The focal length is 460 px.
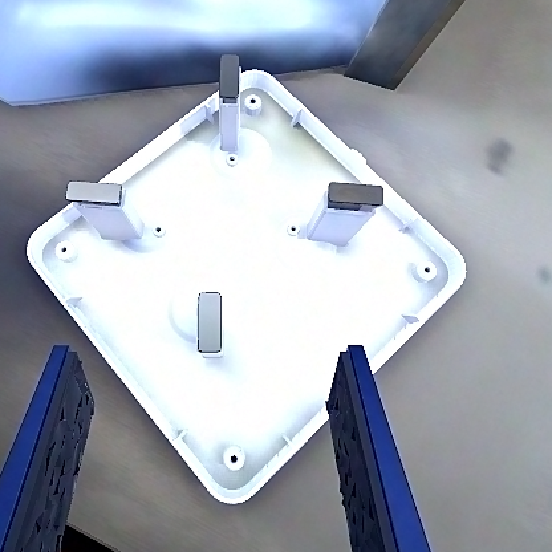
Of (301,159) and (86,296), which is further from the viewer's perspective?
(301,159)

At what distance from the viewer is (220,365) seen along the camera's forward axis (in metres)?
0.203

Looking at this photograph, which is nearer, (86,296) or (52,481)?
(52,481)

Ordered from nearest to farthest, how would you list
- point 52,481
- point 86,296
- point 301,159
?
point 52,481 < point 86,296 < point 301,159

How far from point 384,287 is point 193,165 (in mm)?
107

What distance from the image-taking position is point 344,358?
0.117 m

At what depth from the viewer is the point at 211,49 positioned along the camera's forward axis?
0.221 metres

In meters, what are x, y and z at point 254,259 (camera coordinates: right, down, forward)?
(-0.011, -0.009, 0.213)

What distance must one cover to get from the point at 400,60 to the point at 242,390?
0.572 feet

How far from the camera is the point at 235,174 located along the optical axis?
0.717ft

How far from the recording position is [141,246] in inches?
8.15

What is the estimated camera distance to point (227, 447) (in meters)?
0.194

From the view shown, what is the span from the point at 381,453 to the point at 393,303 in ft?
0.400

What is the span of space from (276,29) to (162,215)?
112 millimetres

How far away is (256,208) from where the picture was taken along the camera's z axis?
0.219 m

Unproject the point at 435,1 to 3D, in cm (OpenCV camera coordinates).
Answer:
(6.7, -11.8, 19.4)

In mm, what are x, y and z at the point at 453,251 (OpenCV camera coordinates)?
(77, -12, 212)

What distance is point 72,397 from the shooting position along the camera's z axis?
0.358 feet

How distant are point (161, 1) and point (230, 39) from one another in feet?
0.125

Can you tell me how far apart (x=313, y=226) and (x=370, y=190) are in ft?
0.110

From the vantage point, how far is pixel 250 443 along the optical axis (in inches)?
7.79

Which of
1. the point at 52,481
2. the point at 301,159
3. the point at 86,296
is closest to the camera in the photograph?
the point at 52,481
